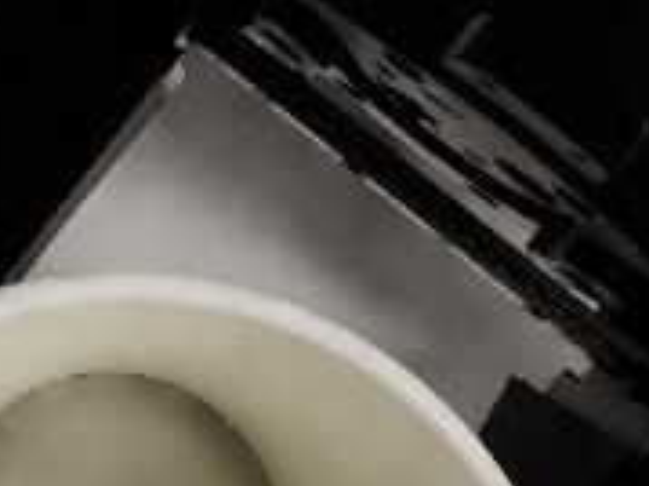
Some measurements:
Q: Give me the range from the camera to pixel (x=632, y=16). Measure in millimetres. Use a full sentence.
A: From where the picture was taken, pixel (x=632, y=16) is about 144mm away.
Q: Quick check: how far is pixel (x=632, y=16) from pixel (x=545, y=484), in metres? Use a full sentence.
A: Pixel (x=545, y=484) lies at a distance from pixel (x=632, y=16) of about 0.058m.
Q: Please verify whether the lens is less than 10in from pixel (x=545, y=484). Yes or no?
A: yes
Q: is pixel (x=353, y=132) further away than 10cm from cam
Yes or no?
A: yes
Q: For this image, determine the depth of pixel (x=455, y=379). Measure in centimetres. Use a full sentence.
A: The distance between the lens and pixel (x=455, y=379) is 21.4cm.
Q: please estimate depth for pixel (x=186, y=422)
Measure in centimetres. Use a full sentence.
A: Pixel (x=186, y=422) is at a depth of 18.6cm.
